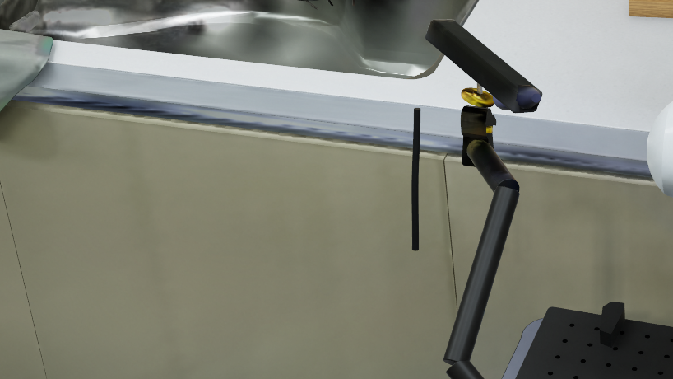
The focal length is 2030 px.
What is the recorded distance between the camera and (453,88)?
2678 millimetres

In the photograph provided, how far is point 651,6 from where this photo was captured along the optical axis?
2767 mm

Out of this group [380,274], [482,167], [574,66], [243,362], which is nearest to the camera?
[482,167]

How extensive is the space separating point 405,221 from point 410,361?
25.1cm

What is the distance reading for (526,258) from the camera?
2751 mm

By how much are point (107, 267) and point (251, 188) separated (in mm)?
321

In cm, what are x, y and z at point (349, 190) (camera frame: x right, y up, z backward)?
(1.8, -0.2, -279.8)

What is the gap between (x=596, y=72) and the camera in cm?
267.5

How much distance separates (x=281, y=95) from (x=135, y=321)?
0.55 metres

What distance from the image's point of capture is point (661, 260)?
105.13 inches

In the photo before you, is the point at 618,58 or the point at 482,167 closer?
the point at 482,167

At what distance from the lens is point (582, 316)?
7.813 ft

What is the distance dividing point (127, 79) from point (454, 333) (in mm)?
822

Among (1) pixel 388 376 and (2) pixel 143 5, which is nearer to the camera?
(1) pixel 388 376

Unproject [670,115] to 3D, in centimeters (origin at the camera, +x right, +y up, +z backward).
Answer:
(32.2, 7.1, -195.7)

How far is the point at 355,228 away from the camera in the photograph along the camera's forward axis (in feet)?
9.29

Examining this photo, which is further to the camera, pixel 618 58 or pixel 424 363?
pixel 424 363

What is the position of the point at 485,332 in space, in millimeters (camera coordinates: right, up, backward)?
(210, -200, -2854)

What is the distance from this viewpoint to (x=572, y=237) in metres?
2.70

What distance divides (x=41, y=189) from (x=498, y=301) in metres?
0.71

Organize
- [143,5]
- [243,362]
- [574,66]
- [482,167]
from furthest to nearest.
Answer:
[143,5]
[243,362]
[574,66]
[482,167]

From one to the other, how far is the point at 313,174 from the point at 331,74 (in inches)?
5.94

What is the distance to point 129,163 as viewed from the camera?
292.0 centimetres
